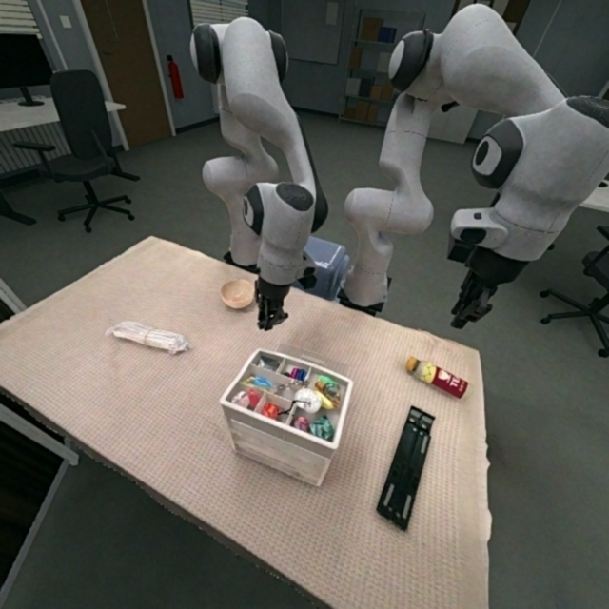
Query: Could you work out the distance between the black folded stand @ (403, 470) and the bottle @ (461, 392)? Measure in cm.
Result: 27.0
Query: Could you work out the distance between the spot at (406, 492) and the beige bowl @ (239, 297)? Measure in cm.
Result: 74.0
Query: Could you work out the distance between the spot at (478, 51) and the spot at (220, 534)? Measure in cm.
Result: 99.8
Query: Could you work out the distance between the spot at (62, 393) and the spot at (286, 139)? Measure in cm.
Result: 82.7
Query: Could you work out the distance between the spot at (153, 493) and the spot at (220, 173)? Measure in cm.
Result: 86.6
Query: Depth estimate for the spot at (220, 173), please. Measure in cm.
Result: 86.5
Query: I want the one farther from the camera, the spot at (62, 393) or the spot at (286, 139).
Result: spot at (62, 393)
